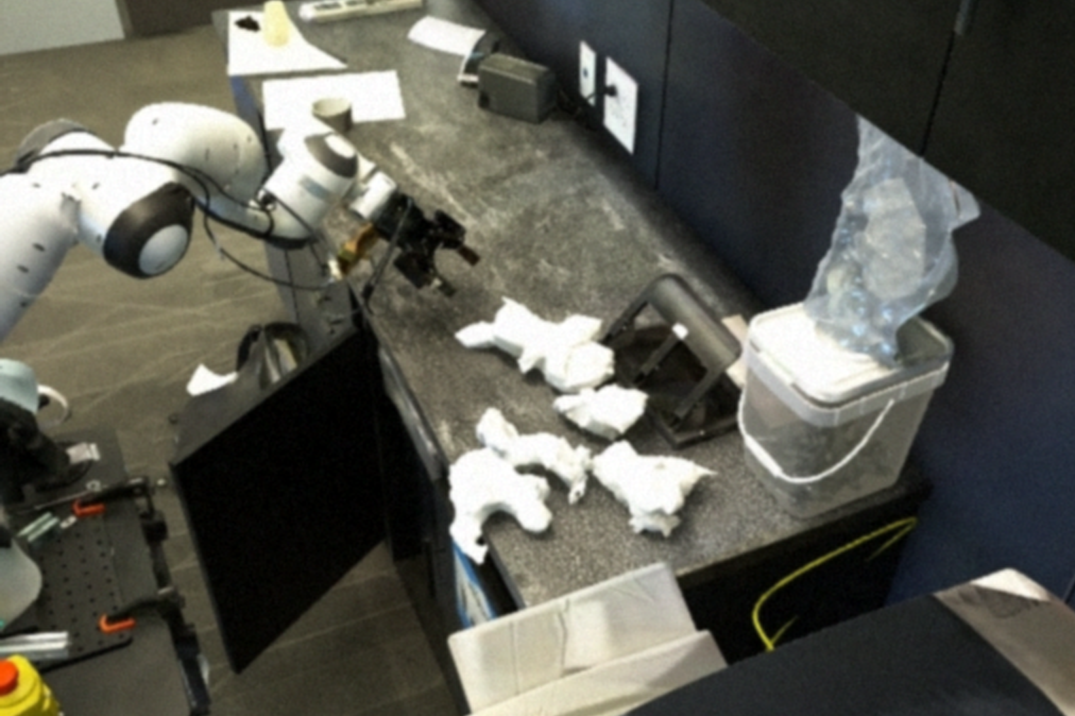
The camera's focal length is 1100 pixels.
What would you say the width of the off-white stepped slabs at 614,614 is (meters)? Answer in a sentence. The real-world width of the off-white stepped slabs at 614,614 is close to 0.09 m.
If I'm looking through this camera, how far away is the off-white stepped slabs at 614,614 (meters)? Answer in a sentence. The off-white stepped slabs at 614,614 is at a depth of 1.36 m.
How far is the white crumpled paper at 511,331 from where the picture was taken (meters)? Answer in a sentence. From the lens, the white crumpled paper at 511,331 is about 1.73 m away.
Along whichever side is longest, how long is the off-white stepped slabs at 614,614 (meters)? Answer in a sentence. Judging from the image, the off-white stepped slabs at 614,614 is about 0.29 m long.
